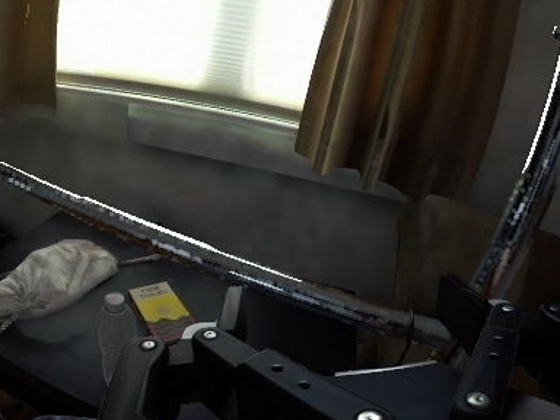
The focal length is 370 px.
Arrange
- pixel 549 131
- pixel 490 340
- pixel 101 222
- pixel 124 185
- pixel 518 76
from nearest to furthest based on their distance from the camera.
pixel 490 340 < pixel 549 131 < pixel 101 222 < pixel 518 76 < pixel 124 185

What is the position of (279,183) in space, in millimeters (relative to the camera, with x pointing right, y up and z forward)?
(-2, 89, 1230)

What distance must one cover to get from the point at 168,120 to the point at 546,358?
120.7 cm

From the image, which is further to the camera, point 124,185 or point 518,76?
point 124,185

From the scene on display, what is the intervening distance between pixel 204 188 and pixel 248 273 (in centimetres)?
104.2

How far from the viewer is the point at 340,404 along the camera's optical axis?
0.070 m

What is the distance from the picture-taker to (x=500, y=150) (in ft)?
3.726

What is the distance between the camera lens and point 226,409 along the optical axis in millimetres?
104

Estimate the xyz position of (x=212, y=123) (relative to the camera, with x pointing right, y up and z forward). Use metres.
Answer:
(-0.216, 0.277, 1.155)

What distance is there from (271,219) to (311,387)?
47.63 inches

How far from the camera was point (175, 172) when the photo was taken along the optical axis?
48.81 inches

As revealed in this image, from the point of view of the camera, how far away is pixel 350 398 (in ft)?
0.236

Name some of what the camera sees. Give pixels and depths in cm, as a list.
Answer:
- white drawstring bag (21, 296): 63.1 cm
- clothes rack (312, 295): 24.1 cm

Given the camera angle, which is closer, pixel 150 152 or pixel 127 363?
pixel 127 363

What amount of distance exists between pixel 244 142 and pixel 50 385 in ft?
2.918

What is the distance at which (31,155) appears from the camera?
1.248 meters

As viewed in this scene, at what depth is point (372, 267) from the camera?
1339 millimetres

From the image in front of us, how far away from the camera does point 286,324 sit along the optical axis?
31.89 inches
